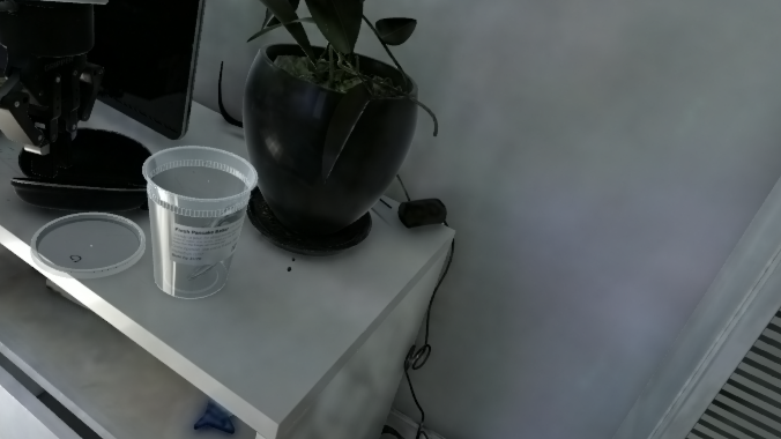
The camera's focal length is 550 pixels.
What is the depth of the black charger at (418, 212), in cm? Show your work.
True size ≈ 7.8 cm
Opposite edges: (398, 213), (447, 212)
Apparent size = √((447 - 398)² + (213 - 212)²) = 49 px
Distance from the camera = focal length × true size / apparent size = 550 × 7.8 / 49 = 87.6 cm
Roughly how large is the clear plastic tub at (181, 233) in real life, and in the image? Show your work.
True size ≈ 16.8 cm
Opposite edges: (196, 145), (213, 293)
Apparent size = √((213 - 196)² + (293 - 145)²) = 149 px
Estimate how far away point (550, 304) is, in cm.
92.4
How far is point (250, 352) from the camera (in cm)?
56.3
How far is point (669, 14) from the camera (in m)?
0.727
